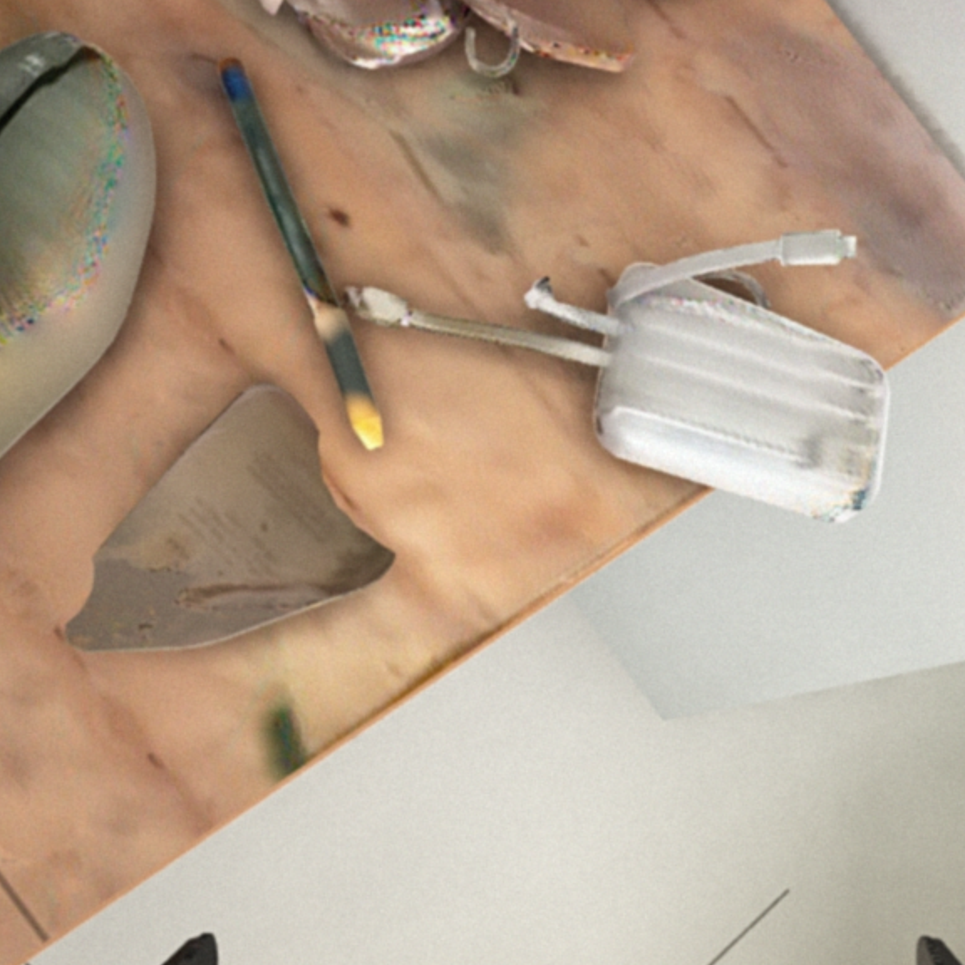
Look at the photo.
Among the grey-brown triangular shard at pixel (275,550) and the white power bank at pixel (667,335), the end effector's fingertips are closer to the grey-brown triangular shard.
Among the dark green pen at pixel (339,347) and the spot at (283,186), the end effector's fingertips are closer to the dark green pen.
